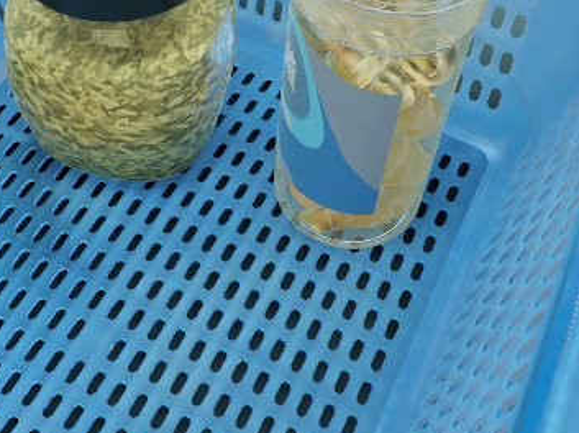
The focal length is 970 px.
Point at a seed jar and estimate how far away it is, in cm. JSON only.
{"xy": [173, 76], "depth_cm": 30.0}
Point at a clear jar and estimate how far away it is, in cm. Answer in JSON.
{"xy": [346, 161], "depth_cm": 28.9}
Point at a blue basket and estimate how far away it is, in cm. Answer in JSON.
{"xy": [545, 194], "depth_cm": 29.5}
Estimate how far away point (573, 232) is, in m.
0.233
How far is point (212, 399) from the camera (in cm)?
29.5
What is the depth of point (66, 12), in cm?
28.4
